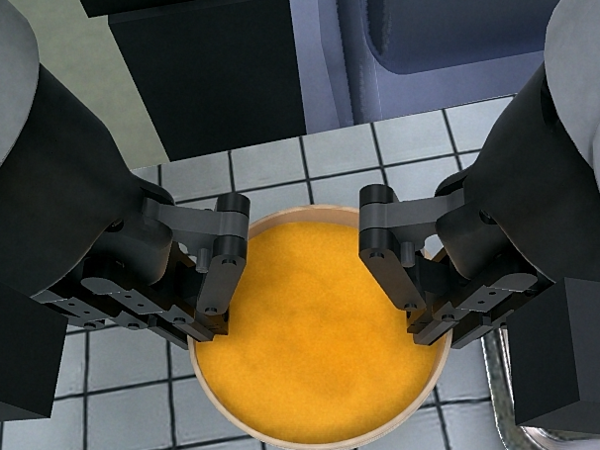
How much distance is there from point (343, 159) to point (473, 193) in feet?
0.84

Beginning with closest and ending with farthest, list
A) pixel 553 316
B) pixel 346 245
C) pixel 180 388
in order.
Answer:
1. pixel 553 316
2. pixel 346 245
3. pixel 180 388

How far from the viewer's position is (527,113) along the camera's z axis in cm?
18.6

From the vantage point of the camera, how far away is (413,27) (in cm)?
62.4

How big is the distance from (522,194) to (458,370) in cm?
22.4

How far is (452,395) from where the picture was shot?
38.6 centimetres

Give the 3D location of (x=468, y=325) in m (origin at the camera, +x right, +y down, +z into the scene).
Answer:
(0.072, 0.043, 0.301)

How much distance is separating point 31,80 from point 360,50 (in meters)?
0.53

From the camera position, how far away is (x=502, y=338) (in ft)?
1.26

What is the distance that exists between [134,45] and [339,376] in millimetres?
355

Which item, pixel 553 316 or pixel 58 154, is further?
pixel 58 154

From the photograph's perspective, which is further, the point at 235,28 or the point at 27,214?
the point at 235,28

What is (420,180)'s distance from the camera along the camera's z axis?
0.45m

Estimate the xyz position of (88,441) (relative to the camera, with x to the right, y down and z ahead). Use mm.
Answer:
(-117, 120, 393)

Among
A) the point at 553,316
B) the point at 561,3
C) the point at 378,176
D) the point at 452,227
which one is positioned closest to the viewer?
the point at 553,316

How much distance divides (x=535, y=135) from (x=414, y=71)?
515 mm

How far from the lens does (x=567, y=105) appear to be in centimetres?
15.8

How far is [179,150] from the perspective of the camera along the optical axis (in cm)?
69.9

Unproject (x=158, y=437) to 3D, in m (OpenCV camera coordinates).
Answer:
(-0.078, 0.118, 0.391)

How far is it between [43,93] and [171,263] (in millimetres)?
103

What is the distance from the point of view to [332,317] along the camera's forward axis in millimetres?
336

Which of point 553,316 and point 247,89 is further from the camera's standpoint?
point 247,89

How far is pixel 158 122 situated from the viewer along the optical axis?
65.5cm
